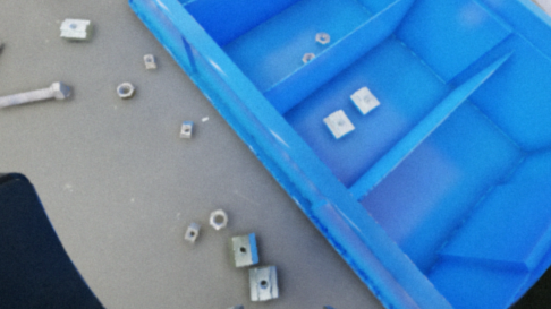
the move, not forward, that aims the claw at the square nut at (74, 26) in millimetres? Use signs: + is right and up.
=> [-175, 125]
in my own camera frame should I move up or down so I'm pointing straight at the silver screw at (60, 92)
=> up
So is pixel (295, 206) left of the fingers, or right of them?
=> right
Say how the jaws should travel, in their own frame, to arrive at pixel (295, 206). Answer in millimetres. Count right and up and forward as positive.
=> [10, -10, 96]
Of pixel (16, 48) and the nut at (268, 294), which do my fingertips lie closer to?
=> nut at (268, 294)
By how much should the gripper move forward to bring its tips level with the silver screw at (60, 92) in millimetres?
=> 118
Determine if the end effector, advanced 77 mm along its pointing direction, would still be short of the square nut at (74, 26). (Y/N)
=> Y
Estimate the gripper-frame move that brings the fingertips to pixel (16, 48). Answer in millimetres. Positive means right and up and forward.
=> [-219, 107, 148]
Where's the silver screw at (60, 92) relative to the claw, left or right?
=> left
